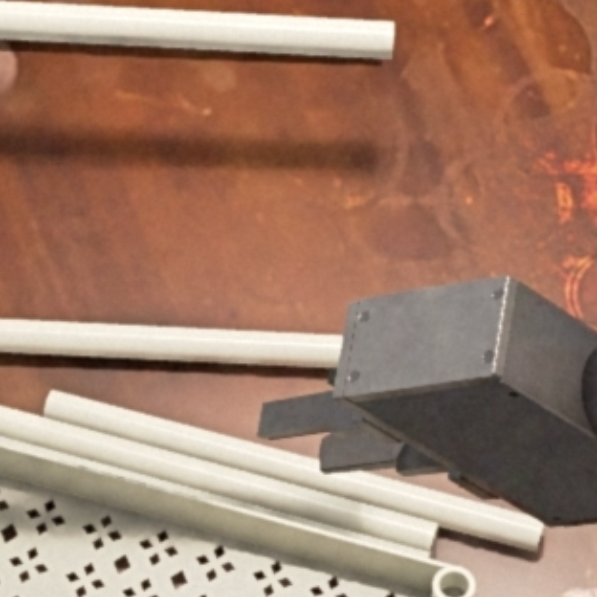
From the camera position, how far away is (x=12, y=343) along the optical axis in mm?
2123

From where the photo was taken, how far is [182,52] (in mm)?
2222

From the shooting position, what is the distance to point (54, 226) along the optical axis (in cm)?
217.2

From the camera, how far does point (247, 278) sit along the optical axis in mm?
2158

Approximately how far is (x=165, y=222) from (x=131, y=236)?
0.061 ft

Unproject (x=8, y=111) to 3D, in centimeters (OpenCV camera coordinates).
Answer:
(-14.5, -9.3, 220.4)

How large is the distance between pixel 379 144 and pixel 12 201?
0.18m

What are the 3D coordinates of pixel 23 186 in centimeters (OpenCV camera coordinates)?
(-13.6, -5.5, 218.3)

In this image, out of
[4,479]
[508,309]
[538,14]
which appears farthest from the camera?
[538,14]

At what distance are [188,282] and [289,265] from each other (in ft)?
0.17

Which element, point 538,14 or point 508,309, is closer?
point 508,309

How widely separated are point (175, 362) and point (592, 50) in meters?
0.28

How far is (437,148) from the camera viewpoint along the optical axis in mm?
2196

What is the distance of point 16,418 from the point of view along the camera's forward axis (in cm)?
210.2

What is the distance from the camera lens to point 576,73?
2.22m

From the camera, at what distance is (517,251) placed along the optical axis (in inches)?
85.33

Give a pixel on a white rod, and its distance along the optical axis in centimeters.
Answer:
(88, 418), 210.3 centimeters
